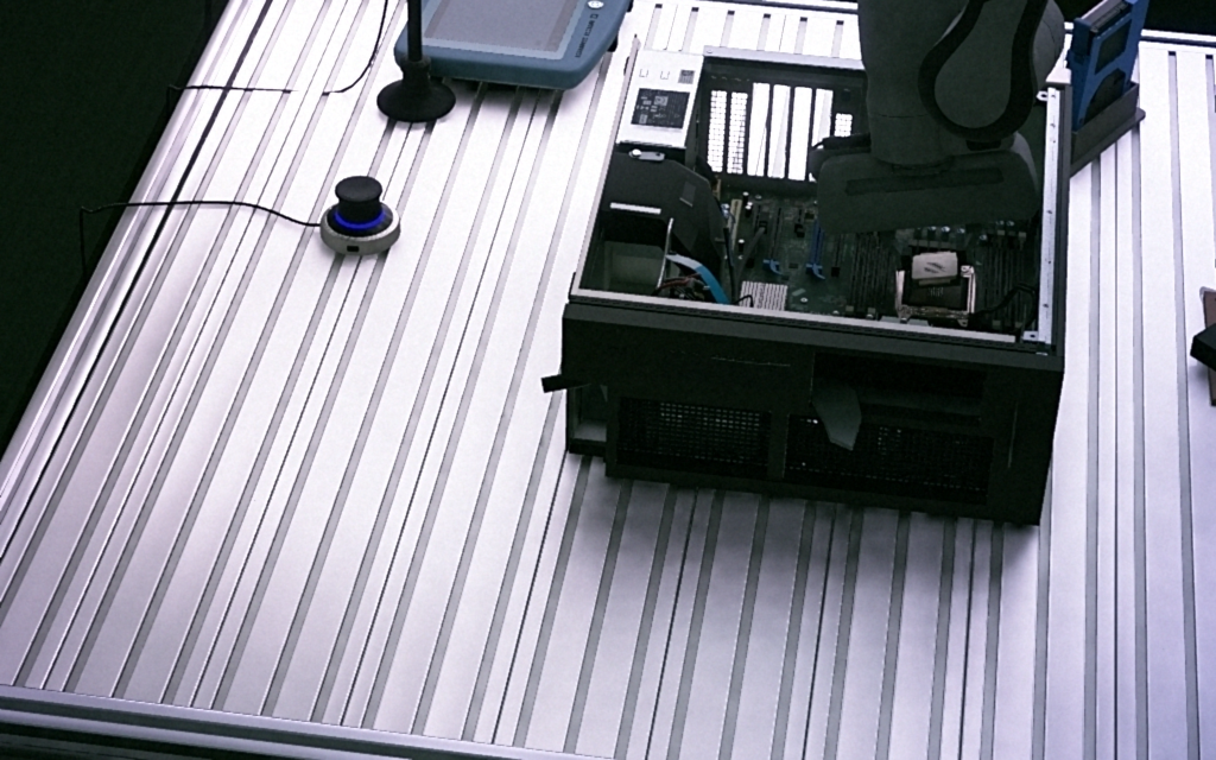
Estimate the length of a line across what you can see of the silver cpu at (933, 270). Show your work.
Physical size ≈ 4.8 cm
Endpoints: (909, 272), (961, 268)
Size in the image = √((961 − 909)² + (272 − 268)²) = 52 px
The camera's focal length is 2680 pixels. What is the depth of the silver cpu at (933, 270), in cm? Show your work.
Depth = focal length × physical size ÷ size in the image = 2680 × 4.8 ÷ 52 = 247.4 cm
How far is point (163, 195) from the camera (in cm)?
263.9
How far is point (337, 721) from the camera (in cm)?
208.4
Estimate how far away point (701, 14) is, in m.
2.929
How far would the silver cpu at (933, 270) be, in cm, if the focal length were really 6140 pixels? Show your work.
Depth = focal length × physical size ÷ size in the image = 6140 × 4.8 ÷ 52 = 566.8 cm
